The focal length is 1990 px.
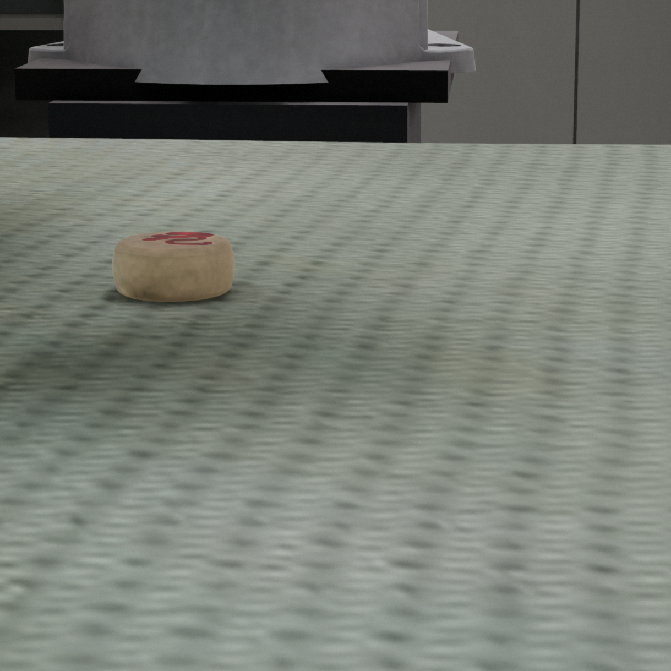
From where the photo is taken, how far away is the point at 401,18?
0.801 m

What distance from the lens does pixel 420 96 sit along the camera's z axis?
2.540ft

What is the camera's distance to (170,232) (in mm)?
420

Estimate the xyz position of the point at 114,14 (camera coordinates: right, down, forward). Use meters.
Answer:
(-0.088, -0.128, 0.793)

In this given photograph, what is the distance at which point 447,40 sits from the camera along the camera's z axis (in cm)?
86.8

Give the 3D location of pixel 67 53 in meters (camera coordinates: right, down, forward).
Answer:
(-0.110, -0.116, 0.821)

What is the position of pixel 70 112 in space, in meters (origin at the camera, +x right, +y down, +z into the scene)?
(-0.103, -0.087, 0.777)

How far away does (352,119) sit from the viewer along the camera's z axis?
2.521 ft

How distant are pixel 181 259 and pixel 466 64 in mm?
441

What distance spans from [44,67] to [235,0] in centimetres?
8.2

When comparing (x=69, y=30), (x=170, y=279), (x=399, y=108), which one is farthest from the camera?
(x=69, y=30)

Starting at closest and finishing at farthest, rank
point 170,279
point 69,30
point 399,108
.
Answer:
point 170,279 → point 399,108 → point 69,30

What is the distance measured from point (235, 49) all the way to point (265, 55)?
1.1 cm

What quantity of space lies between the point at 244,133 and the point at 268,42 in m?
0.036

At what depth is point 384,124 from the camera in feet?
2.519

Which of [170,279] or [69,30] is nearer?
[170,279]

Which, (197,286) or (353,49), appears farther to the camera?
(353,49)

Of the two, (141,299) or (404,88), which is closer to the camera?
(141,299)

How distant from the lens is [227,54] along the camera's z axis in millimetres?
769

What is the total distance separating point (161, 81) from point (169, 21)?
24 mm

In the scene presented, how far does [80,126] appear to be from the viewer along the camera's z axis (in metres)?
0.778

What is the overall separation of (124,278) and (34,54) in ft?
1.476

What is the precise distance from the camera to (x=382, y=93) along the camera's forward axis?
0.775 m
